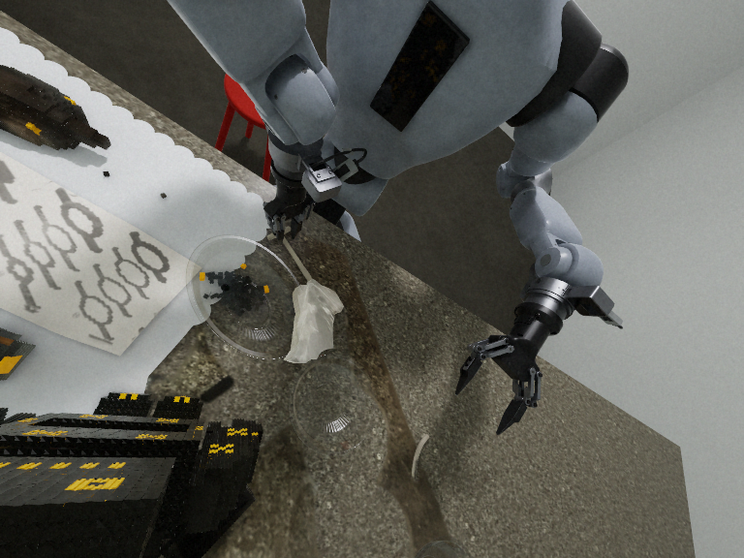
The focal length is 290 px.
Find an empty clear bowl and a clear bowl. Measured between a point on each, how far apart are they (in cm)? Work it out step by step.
Empty clear bowl: at (331, 418), depth: about 56.4 cm
Clear bowl: at (266, 325), depth: about 55.8 cm
Difference in the image plane: about 22.1 cm
Depth difference = 56.4 - 55.8 = 0.6 cm
Total distance = sqrt(difference in the image plane^2 + depth difference^2) = sqrt(22.1^2 + 0.6^2) = 22.1 cm
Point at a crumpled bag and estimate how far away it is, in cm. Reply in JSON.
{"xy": [326, 306], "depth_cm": 55.5}
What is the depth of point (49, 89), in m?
0.469
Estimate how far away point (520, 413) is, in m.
0.431
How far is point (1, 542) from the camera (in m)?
0.117
